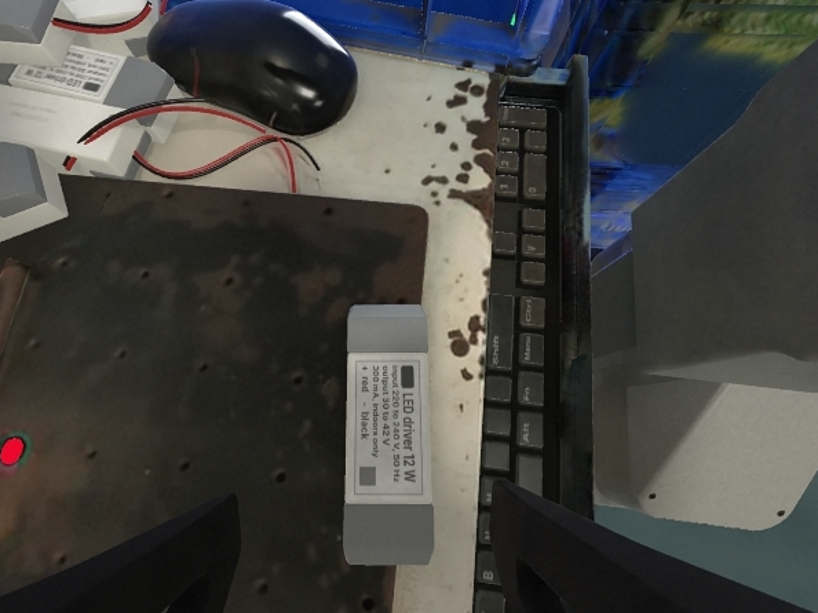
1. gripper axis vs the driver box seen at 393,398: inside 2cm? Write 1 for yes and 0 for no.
1
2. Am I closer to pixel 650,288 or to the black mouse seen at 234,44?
The black mouse seen at 234,44
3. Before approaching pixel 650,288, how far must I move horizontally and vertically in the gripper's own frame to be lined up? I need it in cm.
Right by 24.1cm, up by 2.3cm
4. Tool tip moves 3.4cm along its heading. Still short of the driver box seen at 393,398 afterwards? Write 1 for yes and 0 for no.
1
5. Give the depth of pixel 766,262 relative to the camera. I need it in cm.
22.0cm
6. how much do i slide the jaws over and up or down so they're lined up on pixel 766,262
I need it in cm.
Right by 23.7cm, up by 4.9cm
